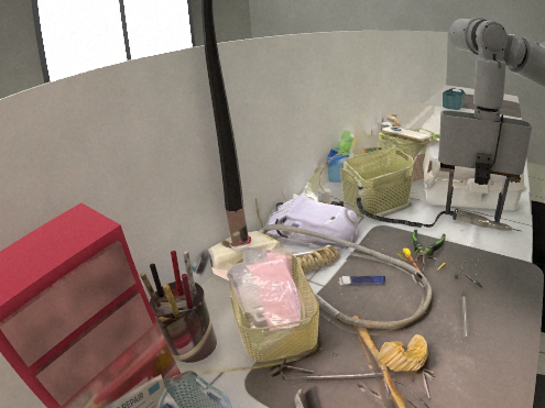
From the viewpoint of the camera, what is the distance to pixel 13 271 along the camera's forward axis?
241mm

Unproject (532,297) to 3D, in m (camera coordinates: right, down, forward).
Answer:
(0.453, 0.163, 0.491)

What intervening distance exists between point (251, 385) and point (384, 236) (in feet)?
1.376

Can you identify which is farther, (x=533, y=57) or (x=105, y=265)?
(x=533, y=57)

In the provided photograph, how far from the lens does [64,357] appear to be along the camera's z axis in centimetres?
24.9

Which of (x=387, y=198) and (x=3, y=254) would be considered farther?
(x=387, y=198)

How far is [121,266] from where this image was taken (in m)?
0.295

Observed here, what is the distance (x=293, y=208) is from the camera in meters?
0.720

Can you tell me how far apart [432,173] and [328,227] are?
297 mm

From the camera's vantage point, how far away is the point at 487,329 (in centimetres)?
45.6

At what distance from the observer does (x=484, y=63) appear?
45.5cm

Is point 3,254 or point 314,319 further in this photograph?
point 314,319

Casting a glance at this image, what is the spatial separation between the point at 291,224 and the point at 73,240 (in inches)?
19.23

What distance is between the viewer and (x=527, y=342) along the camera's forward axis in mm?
413

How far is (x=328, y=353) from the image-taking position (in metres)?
0.468

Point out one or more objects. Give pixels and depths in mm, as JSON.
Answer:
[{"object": "red drawers", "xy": [58, 328], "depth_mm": 244}, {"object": "gray work mat", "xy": [484, 406], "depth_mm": 345}]

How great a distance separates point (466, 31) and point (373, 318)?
49.0cm

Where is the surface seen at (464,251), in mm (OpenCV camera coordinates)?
(381, 94, 634)
